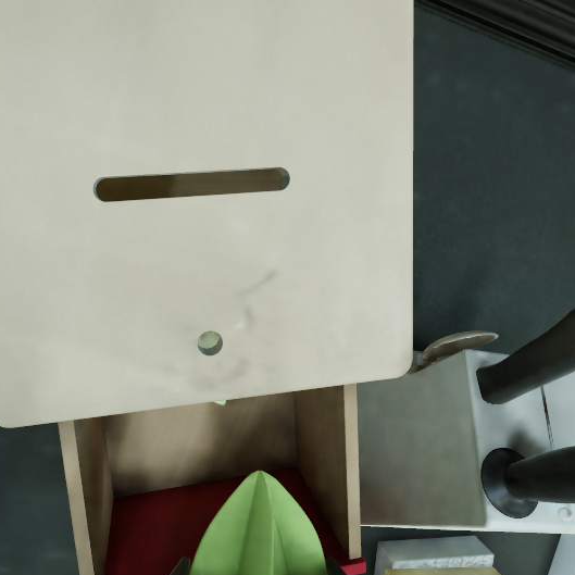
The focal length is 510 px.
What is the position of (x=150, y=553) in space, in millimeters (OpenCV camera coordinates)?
(-62, 120, 224)

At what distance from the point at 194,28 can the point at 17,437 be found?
0.742ft

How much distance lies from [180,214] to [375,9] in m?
0.092

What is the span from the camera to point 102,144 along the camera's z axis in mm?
155

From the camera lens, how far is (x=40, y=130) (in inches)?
5.90

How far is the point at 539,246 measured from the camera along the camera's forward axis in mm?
331

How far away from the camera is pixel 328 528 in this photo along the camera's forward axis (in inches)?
9.37

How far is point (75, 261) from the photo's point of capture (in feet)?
0.518

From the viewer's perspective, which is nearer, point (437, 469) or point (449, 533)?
point (437, 469)

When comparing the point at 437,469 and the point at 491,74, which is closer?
the point at 437,469

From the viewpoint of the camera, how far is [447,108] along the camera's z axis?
301mm

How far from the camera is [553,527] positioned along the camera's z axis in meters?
0.194

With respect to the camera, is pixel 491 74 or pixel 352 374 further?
pixel 491 74

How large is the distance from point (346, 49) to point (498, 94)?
17.4 cm

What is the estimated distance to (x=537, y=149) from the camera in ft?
1.050

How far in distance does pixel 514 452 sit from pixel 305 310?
0.316 ft

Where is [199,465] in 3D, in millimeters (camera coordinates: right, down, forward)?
(-49, 98, 278)

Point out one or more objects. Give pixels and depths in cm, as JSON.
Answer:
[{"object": "box", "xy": [91, 183], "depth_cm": 15.6}, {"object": "green toy star fruit", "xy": [273, 552], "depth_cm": 15.3}, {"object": "toy knife", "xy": [574, 348], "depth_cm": 16.5}, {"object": "rice", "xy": [452, 553], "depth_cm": 33.0}]
